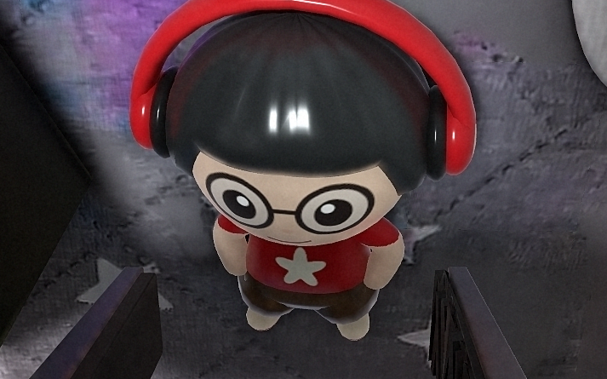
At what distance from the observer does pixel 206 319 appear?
0.205 metres

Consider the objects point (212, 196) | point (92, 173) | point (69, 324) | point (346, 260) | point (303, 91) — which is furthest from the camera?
point (69, 324)

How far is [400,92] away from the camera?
4.81 inches

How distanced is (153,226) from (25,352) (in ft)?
0.214

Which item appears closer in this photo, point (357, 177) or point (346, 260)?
point (357, 177)

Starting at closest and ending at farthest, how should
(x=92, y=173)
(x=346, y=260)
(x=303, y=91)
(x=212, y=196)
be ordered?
(x=303, y=91)
(x=212, y=196)
(x=346, y=260)
(x=92, y=173)

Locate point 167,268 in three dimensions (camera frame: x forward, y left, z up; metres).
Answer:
(0.196, 0.039, -0.023)

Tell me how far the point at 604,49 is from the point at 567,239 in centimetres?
6.3

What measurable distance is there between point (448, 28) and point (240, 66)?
6.1cm

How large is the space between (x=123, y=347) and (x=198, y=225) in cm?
6.9

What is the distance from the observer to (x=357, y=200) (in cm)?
12.8

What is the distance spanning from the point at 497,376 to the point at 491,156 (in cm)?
8.3

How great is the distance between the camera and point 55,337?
211mm

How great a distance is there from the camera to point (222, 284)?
198mm

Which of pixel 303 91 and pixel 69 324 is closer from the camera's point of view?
pixel 303 91

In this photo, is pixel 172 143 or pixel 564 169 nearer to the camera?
pixel 172 143

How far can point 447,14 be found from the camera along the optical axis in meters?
0.155

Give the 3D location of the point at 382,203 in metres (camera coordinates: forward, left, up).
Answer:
(0.134, -0.016, -0.003)

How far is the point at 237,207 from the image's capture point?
0.434ft

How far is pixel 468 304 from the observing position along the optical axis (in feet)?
0.405

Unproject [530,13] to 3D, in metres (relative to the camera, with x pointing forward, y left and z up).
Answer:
(0.154, -0.053, 0.041)

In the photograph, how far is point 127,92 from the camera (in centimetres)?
16.9

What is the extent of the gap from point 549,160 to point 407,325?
0.066 m
